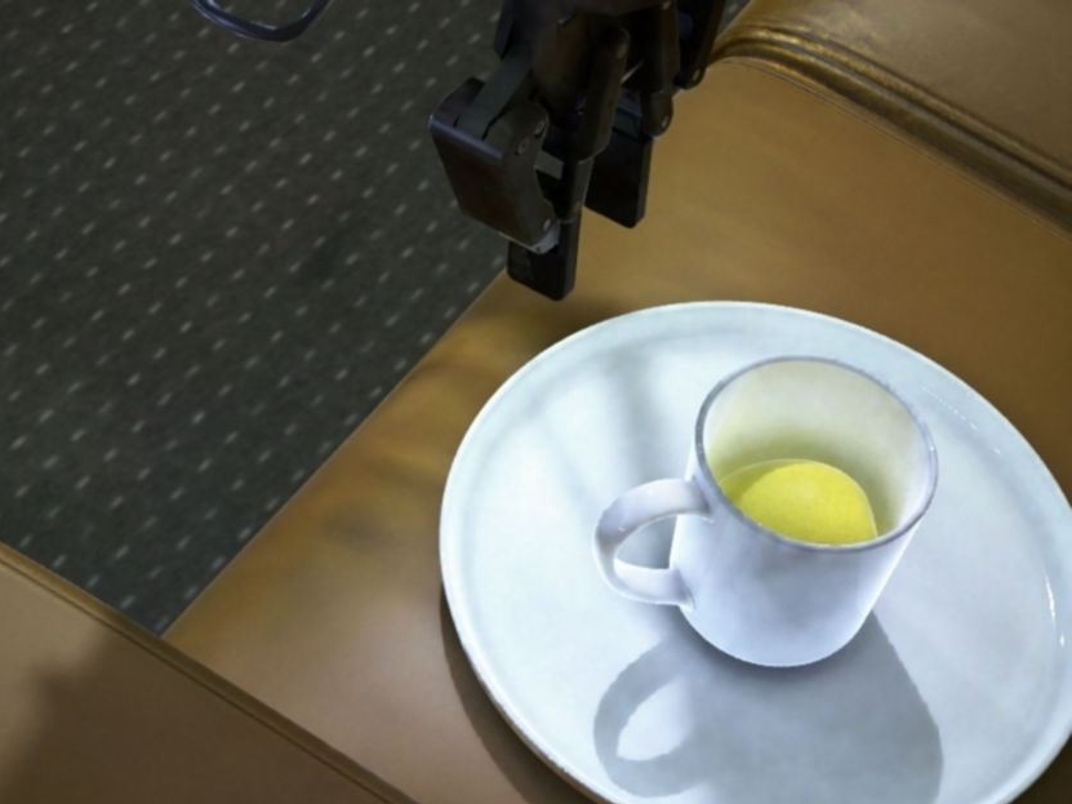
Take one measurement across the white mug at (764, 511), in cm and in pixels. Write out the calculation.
Actual size ≈ 12.0 cm
Endpoints: (696, 630), (850, 362)
Size in pixels = √((850 - 696)² + (630 - 362)²) = 309 px
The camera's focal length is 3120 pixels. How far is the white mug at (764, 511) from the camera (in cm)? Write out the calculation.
Depth = focal length · actual size / size in pixels = 3120 · 12.0 / 309 = 121.2 cm
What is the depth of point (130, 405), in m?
1.913
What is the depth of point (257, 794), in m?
0.922
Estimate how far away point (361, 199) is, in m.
2.034
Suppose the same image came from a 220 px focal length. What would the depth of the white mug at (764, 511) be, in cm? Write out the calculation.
Depth = focal length · actual size / size in pixels = 220 · 12.0 / 309 = 8.5 cm
